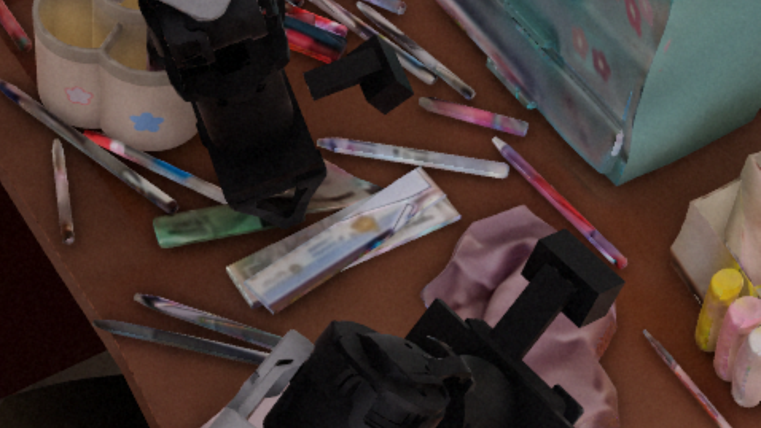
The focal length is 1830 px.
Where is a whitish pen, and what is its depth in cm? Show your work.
Position in the image: (401, 153)
Endpoints: (317, 141), (509, 171)
Apparent size = √((509 − 317)² + (171 − 141)²) = 194 px
Physical size ≈ 13.8 cm
Depth = focal length × physical size ÷ apparent size = 1830 × 13.8 ÷ 194 = 130.2 cm
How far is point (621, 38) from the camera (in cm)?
121.7
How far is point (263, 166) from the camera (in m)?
1.162
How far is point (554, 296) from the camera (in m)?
0.902
